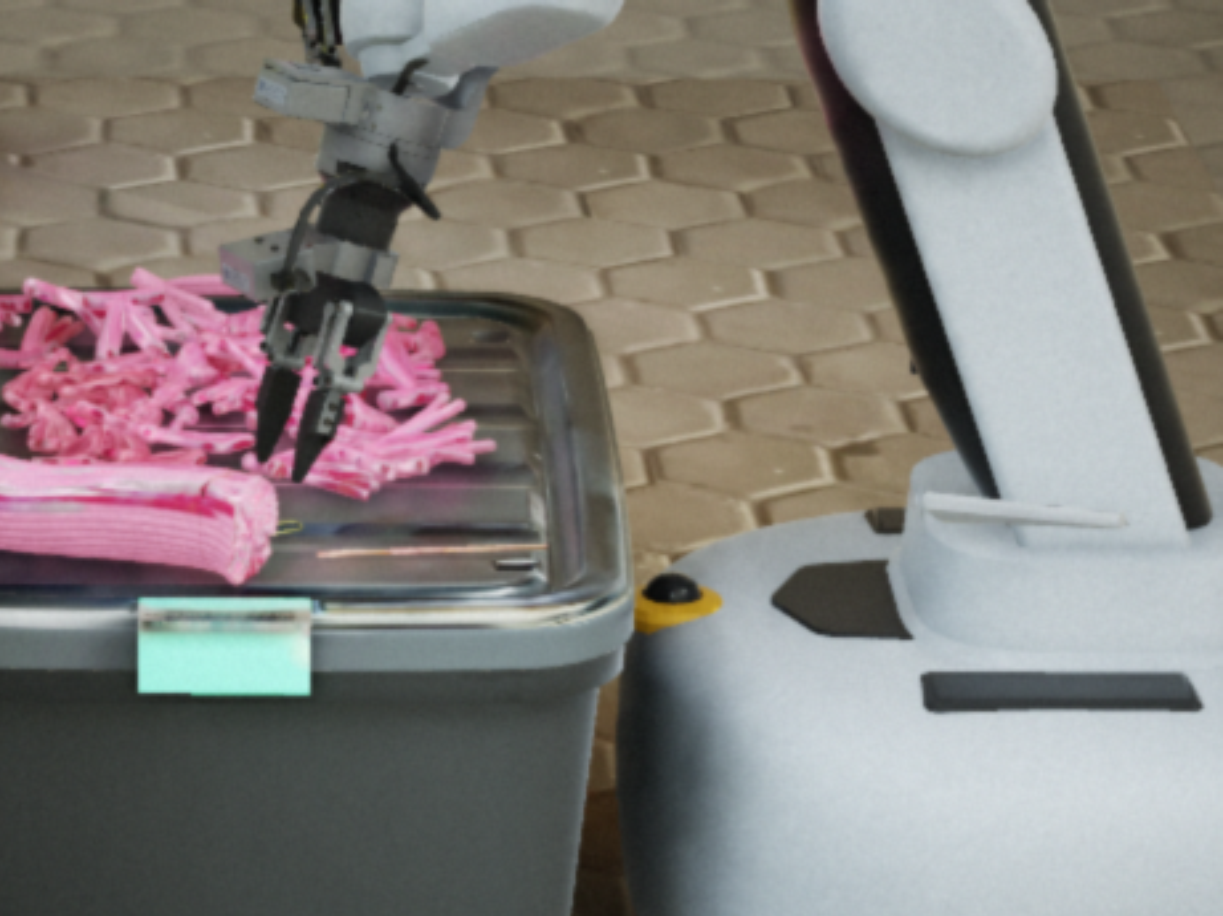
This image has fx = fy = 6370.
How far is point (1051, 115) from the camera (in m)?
4.064
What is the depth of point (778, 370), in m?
5.597
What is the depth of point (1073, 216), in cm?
408.0
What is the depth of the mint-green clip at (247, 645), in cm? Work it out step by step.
True span ≈ 10.3 cm
Edge pixels: (138, 645), (309, 645)
Span in pixels = 309 - 138 = 171 px
Depth = focal length · true span / span in pixels = 6370 · 10.3 / 171 = 383.7 cm
